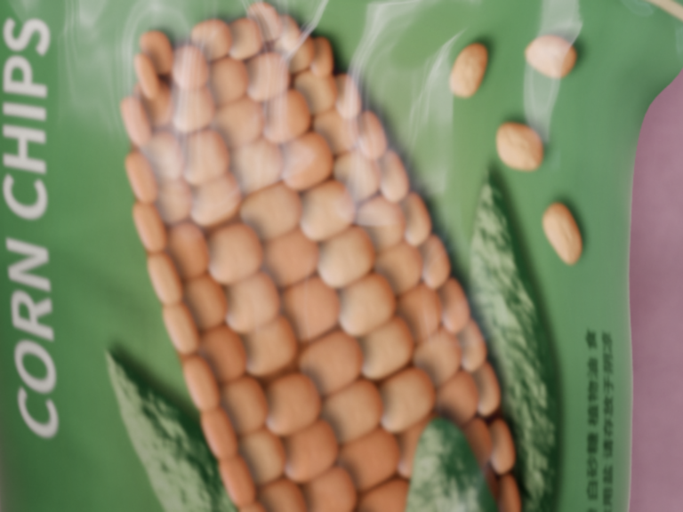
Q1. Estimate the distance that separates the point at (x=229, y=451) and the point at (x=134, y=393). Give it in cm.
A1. 1.3 centimetres

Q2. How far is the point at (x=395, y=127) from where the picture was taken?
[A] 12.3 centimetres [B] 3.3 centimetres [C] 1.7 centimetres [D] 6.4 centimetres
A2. [A]

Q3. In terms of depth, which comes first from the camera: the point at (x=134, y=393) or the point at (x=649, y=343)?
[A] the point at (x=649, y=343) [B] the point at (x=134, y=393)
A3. [B]

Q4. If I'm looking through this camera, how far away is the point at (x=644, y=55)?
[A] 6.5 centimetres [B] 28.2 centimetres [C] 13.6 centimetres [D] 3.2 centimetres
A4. [C]

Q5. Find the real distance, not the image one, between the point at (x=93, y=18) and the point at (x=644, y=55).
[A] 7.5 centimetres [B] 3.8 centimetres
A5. [A]

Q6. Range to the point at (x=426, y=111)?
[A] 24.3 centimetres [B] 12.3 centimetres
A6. [B]

